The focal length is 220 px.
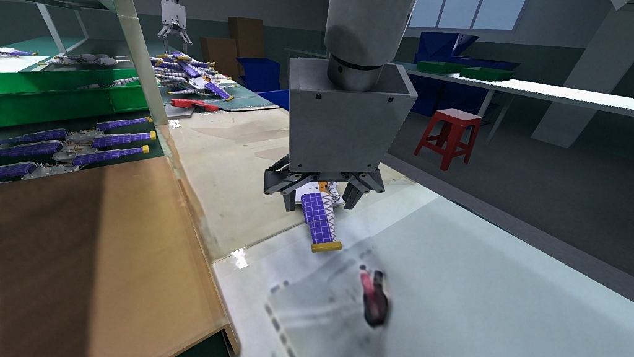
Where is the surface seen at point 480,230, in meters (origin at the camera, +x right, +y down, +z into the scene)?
(0.279, 0.090, 0.381)

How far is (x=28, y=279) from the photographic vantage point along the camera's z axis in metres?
0.201

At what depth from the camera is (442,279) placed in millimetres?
297

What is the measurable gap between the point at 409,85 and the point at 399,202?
0.308m

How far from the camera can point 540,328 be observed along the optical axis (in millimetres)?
253

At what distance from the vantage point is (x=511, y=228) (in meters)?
1.510

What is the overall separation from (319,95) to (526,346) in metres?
0.333

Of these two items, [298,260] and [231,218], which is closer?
[298,260]

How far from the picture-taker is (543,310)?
27.1 centimetres

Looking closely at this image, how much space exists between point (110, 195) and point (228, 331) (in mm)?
263

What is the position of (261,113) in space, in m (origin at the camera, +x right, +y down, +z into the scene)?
(-0.208, -0.245, 0.836)

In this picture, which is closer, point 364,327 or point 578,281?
point 364,327

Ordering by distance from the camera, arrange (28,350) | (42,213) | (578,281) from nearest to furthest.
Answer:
(28,350) < (42,213) < (578,281)

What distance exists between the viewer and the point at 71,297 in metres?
0.190

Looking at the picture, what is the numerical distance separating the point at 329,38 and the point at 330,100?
1.45 inches

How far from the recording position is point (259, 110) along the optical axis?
0.859m

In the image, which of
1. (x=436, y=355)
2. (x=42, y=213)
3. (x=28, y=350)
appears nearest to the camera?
(x=28, y=350)

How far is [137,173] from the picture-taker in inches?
14.03

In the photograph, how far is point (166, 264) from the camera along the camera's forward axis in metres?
0.222

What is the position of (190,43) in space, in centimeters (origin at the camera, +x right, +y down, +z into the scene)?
(-60.8, -65.0, 107.0)

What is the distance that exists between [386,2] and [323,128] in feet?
0.287

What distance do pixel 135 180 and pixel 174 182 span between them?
0.057 meters

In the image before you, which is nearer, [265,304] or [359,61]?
[359,61]
